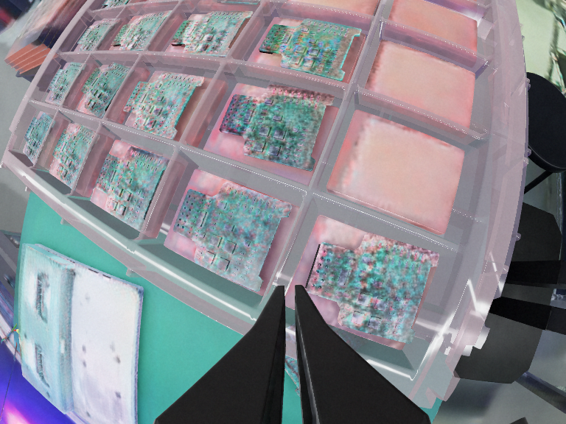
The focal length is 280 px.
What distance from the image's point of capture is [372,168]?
162mm

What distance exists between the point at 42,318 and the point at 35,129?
0.22m

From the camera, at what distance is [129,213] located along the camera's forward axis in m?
0.18

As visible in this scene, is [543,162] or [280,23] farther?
[543,162]

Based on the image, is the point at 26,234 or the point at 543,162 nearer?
the point at 26,234

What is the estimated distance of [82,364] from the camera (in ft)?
0.71

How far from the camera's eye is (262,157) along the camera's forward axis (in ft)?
0.56

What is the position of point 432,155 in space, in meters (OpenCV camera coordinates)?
(0.094, -0.035, 0.156)

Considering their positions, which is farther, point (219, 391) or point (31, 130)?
point (31, 130)

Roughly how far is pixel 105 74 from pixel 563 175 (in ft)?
4.81

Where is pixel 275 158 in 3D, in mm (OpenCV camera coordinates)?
(-4, -32, 168)

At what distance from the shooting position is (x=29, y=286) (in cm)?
22.7

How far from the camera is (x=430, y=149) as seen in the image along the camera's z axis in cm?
15.7

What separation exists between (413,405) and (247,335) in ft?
0.15

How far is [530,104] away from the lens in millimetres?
497

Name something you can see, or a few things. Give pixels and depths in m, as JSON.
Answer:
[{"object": "green circuit board", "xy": [114, 178], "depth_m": 0.190}]

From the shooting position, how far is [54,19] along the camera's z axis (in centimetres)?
56.6

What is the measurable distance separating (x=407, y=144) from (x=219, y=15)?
0.629 ft
